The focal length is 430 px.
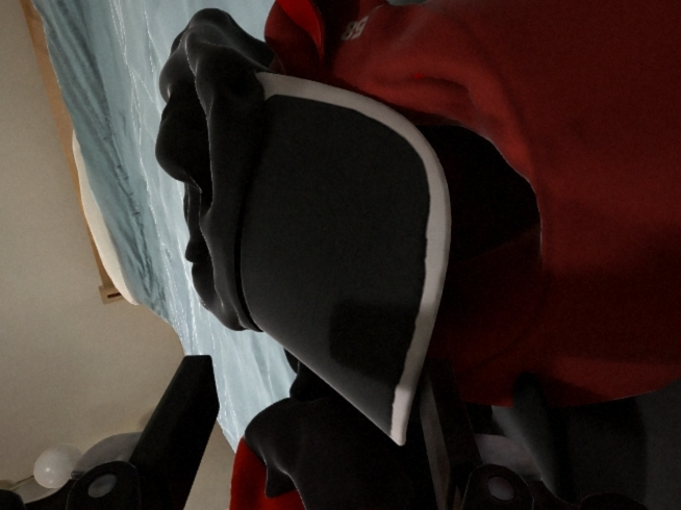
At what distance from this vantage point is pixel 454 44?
0.129m

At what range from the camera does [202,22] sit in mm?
227

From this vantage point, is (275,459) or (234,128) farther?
(275,459)

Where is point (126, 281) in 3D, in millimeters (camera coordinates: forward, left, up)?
(1385, 690, -87)

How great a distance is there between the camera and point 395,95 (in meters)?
0.148

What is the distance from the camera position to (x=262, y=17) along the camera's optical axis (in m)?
0.354

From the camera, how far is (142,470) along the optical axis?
0.088 meters

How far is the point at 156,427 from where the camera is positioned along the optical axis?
3.76 inches

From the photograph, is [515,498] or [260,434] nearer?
[515,498]

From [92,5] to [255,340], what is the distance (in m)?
0.985

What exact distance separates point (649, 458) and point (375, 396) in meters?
0.099

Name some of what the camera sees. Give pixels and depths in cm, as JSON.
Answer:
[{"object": "black cap", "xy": [321, 275], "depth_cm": 13.5}]

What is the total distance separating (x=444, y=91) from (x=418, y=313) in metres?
0.070

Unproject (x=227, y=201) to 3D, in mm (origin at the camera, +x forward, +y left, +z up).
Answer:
(154, 40, 19)

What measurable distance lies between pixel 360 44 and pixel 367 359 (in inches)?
4.70

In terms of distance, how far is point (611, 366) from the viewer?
135 mm

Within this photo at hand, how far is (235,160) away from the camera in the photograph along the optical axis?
15.6 cm

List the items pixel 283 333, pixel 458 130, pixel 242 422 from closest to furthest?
pixel 283 333 < pixel 458 130 < pixel 242 422
